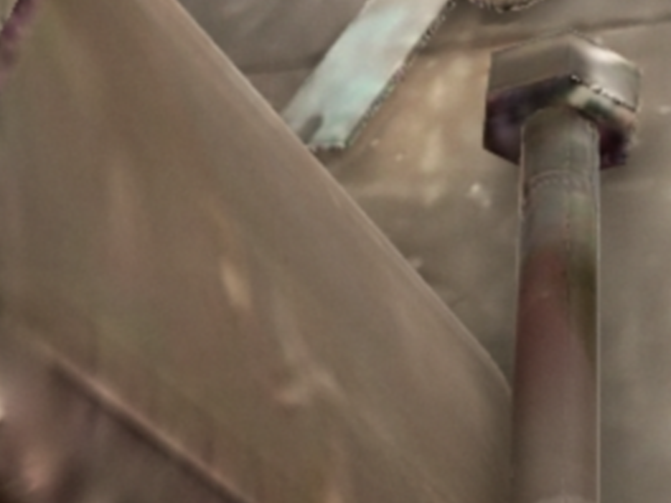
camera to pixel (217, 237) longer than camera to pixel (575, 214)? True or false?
false

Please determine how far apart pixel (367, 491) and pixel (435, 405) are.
Around 2.0 cm, point to point.

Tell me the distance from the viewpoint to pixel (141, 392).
Its depth is about 15.2 cm.

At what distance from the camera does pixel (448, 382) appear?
Roughly 20.1 cm.

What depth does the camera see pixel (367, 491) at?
That's 18.1 cm.

